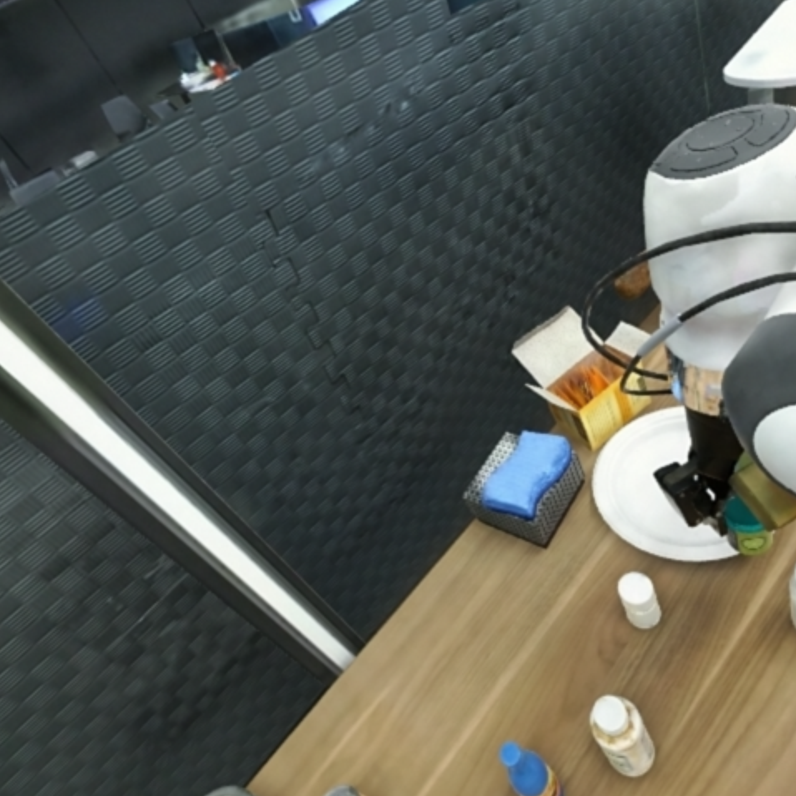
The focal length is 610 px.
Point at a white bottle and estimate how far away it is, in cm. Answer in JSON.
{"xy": [630, 751], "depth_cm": 49.4}
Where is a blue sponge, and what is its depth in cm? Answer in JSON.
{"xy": [517, 496], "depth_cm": 69.4}
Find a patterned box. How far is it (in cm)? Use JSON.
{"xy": [572, 476], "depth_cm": 74.1}
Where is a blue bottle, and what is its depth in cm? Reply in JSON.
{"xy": [539, 791], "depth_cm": 50.2}
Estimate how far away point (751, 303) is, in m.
0.324
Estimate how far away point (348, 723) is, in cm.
66.6
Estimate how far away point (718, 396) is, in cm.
38.0
